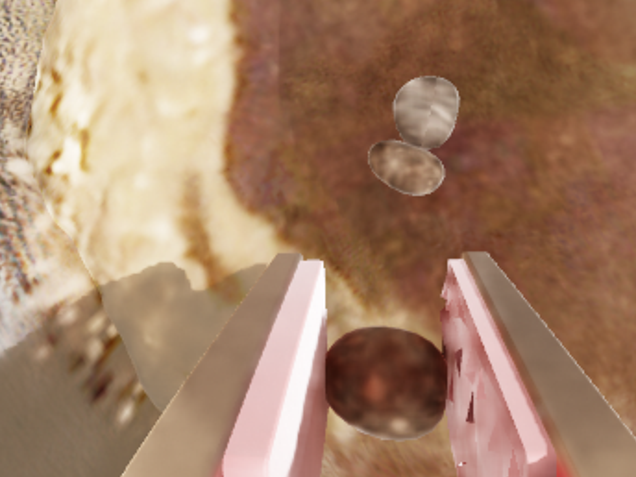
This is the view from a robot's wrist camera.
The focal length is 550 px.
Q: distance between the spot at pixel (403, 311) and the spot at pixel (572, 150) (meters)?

0.048 m.

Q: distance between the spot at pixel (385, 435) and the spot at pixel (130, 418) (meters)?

0.057 m.

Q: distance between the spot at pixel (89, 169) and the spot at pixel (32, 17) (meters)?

0.032 m.

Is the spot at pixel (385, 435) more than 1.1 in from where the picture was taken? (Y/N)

Y.

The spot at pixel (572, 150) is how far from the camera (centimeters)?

10.0 cm.

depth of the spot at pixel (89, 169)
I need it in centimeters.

10.2 cm.

